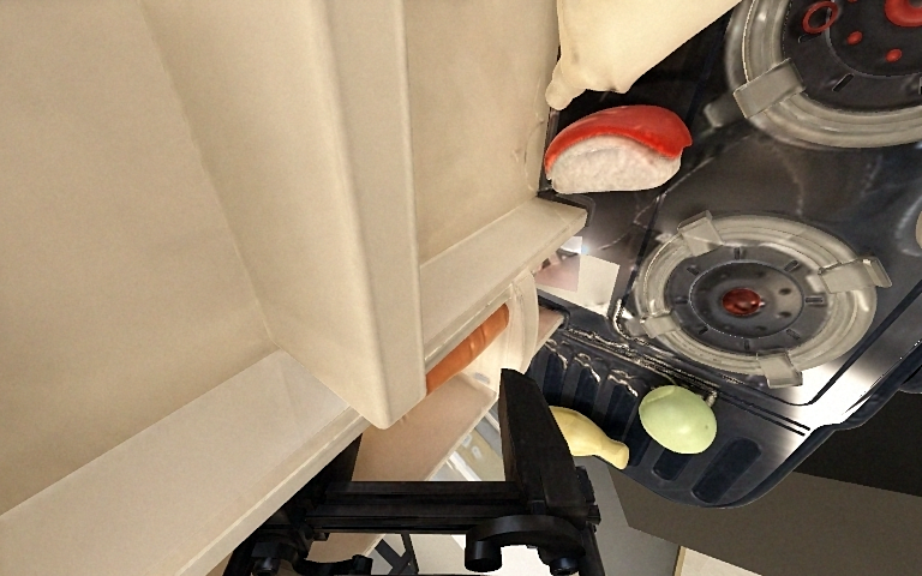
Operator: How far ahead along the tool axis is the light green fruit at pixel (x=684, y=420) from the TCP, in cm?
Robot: approximately 2.1cm
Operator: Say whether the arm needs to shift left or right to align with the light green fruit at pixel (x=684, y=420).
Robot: right
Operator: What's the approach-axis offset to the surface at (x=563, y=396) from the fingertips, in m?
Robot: approximately 0.084m
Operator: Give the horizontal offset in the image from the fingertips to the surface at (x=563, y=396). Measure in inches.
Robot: 3.5in right
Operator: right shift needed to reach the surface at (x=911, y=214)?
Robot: yes
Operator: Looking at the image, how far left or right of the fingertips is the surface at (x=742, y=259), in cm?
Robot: 13.4cm right
